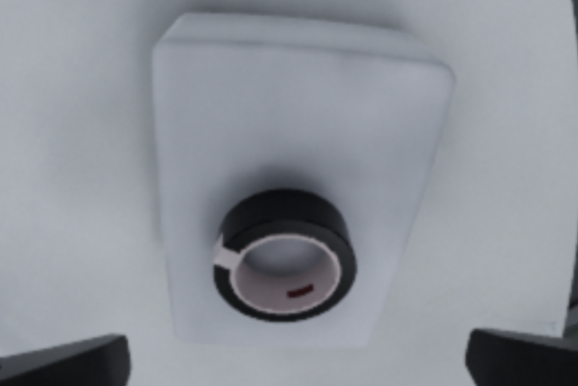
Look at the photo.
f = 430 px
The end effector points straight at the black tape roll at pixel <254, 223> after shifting 12 millimeters to the left and 18 millimeters up.
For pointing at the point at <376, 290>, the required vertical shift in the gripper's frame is down.
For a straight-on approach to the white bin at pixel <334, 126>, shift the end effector 15 millimeters to the right and 51 millimeters up.
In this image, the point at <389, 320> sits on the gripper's right.
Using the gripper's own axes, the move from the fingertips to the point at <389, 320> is 82 millimeters to the right, 86 millimeters down and 175 millimeters forward.
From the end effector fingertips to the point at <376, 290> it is 102 millimeters.
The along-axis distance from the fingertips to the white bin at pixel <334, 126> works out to 58 millimeters.
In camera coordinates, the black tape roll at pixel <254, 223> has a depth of 144 millimeters.
